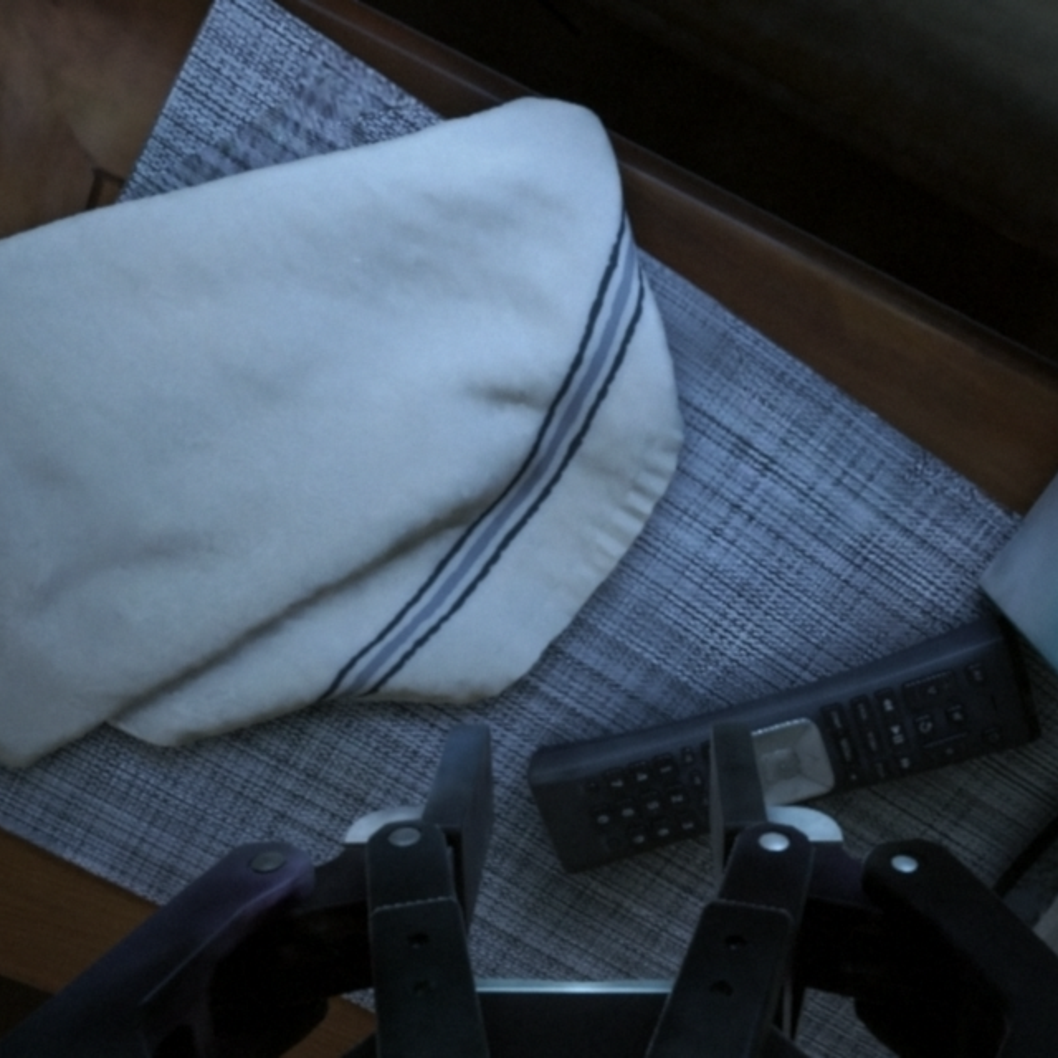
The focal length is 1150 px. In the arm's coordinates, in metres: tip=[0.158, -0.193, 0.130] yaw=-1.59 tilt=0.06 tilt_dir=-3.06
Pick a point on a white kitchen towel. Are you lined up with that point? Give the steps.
White kitchen towel: at (478, 276)
Spot straight below the gripper: (614, 462)
Offset right in the picture ~ -0.044 m
Offset up in the picture ~ 0.065 m
Picture right, in the arm's axes = (cos(yaw), sin(yaw)) = (cos(-1.59), sin(-1.59)) = (-0.019, -1.000)
Picture up, in the arm's axes = (-sin(yaw), cos(yaw)) = (1.000, -0.019)
Move = offset right * picture right + offset up * picture up = -0.044 * (-0.019, -1.000) + 0.065 * (1.000, -0.019) = (0.066, 0.043) m
Target = tip + move = (0.158, -0.193) + (0.066, 0.043) = (0.224, -0.150) m
Distance to move = sqrt(0.066**2 + 0.043**2) = 0.079 m
Lined up (within 0.02 m)? 0.079 >= 0.02, so no
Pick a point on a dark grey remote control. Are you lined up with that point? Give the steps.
Dark grey remote control: at (878, 741)
Spot straight below the gripper: (614, 462)
Offset right in the picture ~ 0.096 m
Offset up in the picture ~ -0.100 m
Picture right, in the arm's axes = (cos(yaw), sin(yaw)) = (cos(-1.59), sin(-1.59)) = (-0.019, -1.000)
Picture up, in the arm's axes = (-sin(yaw), cos(yaw)) = (1.000, -0.019)
Move = offset right * picture right + offset up * picture up = 0.096 * (-0.019, -1.000) + (-0.100) * (1.000, -0.019) = (-0.102, -0.094) m
Target = tip + move = (0.158, -0.193) + (-0.102, -0.094) = (0.056, -0.287) m
Distance to move = sqrt((-0.102)**2 + (-0.094)**2) = 0.139 m
Lined up (within 0.02 m)? 0.139 >= 0.02, so no
